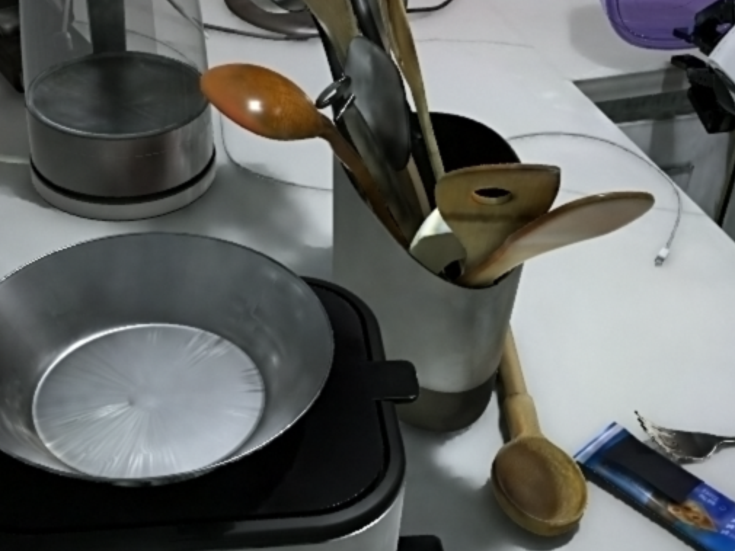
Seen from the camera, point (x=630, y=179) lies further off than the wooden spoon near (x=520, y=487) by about 12 inches.
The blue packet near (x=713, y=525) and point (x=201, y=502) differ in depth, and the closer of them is point (x=201, y=502).
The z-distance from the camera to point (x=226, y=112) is 25 inches.
